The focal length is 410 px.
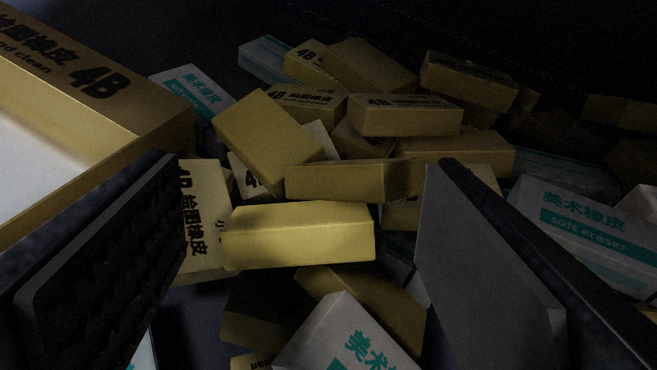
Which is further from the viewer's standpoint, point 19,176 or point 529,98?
point 529,98

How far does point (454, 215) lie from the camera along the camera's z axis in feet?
0.236

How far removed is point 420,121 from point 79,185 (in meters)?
0.109

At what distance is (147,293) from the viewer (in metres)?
0.071

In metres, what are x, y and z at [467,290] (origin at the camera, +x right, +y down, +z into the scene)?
(0.022, 0.016, 0.065)

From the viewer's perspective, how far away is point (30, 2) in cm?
21.6

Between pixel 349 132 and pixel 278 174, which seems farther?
pixel 349 132

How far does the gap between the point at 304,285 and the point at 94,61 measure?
4.53 inches

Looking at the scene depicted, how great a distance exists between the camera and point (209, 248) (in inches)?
4.54

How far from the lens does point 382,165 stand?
103 mm

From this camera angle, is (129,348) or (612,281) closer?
(129,348)

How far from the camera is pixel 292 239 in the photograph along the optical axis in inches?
3.88

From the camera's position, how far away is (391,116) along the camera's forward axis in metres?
0.143

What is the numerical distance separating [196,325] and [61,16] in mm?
189

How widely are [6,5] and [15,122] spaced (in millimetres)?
52

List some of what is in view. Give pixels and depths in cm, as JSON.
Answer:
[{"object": "yellow eraser", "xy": [324, 232], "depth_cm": 9.8}]

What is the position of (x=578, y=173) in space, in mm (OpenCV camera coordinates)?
(91, -4, 154)

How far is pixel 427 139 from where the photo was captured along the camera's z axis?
15.0cm
